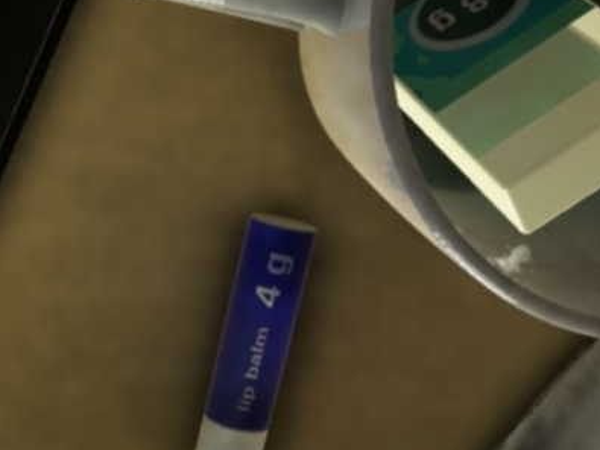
### What's the range from the camera to the small packet at (520, 61)?
23 centimeters

### I want to know how far the blue lip balm tube at (286, 259) is from the camera.
26 centimeters

### How far into the scene is the surface at (568, 423), counting from the camera?
28 centimeters

### what is distance of the surface at (148, 345) to the camera
28 centimeters

### How far does the camera sit from the surface at (125, 380)?
28 centimeters

### distance camera the surface at (196, 60)
26 centimeters

